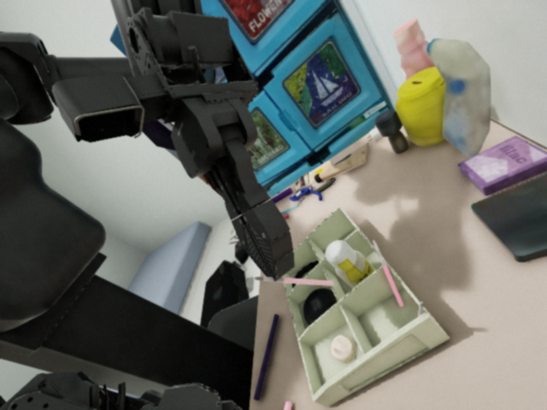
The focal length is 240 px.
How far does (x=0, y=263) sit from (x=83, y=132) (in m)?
0.252

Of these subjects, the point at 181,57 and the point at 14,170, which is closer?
the point at 181,57

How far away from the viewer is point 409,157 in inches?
18.61

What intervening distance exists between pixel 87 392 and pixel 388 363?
303mm

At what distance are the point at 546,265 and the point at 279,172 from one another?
1045 millimetres

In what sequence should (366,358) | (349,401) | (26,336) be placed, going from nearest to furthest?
(366,358) → (349,401) → (26,336)

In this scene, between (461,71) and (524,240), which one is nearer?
(524,240)

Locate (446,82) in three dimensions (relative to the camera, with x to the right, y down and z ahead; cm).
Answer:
(25.9, -18.3, 35.4)

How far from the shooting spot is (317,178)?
0.616 meters

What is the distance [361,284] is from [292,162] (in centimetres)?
90.6

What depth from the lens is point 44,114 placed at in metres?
0.463

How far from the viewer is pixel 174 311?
1.858 metres

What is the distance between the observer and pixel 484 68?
11.65 inches

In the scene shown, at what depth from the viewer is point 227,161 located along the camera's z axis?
23.6 cm

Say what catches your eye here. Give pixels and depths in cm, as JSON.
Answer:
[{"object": "small bottle", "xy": [341, 253], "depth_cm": 31.3}, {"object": "small dark container", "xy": [384, 125], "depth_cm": 45.5}, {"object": "purple small box", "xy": [512, 152], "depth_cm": 32.2}, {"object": "thin pink brush", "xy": [308, 282], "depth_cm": 25.4}, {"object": "grey pouch", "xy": [453, 55], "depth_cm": 32.4}, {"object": "beige cosmetic tube", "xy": [359, 159], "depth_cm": 56.6}]

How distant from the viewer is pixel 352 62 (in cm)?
88.9

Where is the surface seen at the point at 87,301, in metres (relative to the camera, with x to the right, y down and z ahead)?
(-0.387, 0.202, 0.493)

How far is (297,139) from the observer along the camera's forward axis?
1.065 m
